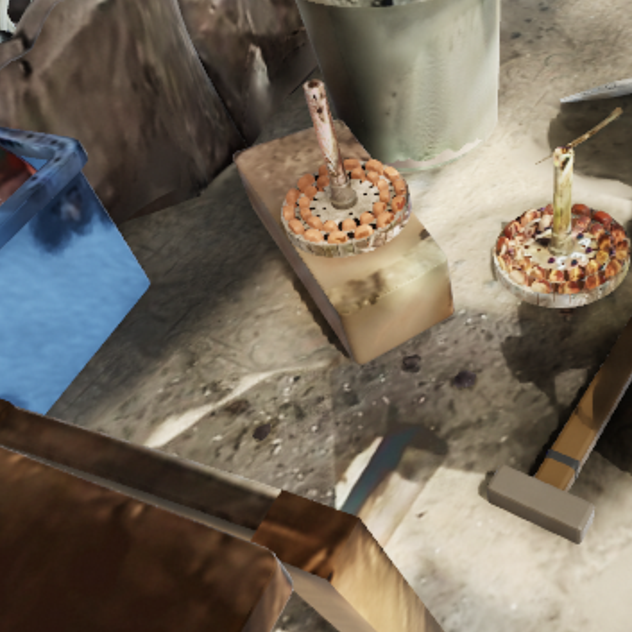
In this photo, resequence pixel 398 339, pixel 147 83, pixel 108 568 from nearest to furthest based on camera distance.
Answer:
pixel 108 568 → pixel 398 339 → pixel 147 83

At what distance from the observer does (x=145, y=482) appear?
14.35 inches

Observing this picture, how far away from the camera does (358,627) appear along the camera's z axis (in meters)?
0.35

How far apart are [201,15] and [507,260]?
1.560 ft

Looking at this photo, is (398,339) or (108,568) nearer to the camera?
(108,568)

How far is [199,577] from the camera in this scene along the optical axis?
0.28 metres

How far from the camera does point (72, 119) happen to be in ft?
2.61

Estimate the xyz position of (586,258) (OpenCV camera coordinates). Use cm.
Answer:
(26.4, -5.5, 66.5)

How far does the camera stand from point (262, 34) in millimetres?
944

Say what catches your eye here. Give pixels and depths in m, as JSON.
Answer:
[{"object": "grey plastic bucket", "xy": [378, 27], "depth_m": 0.724}, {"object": "small stator", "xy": [591, 246], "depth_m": 0.675}, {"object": "wooden block", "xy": [405, 274], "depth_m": 0.627}]

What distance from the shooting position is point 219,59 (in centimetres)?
92.5

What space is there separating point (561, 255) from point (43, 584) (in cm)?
54.4

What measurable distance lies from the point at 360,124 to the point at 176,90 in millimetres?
200

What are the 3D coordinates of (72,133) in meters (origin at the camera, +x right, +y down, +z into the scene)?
(-0.238, -0.177, 0.802)

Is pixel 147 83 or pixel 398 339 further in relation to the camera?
pixel 147 83

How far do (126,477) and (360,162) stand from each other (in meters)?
0.46

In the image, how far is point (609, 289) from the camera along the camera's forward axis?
643mm

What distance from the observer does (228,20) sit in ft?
2.98
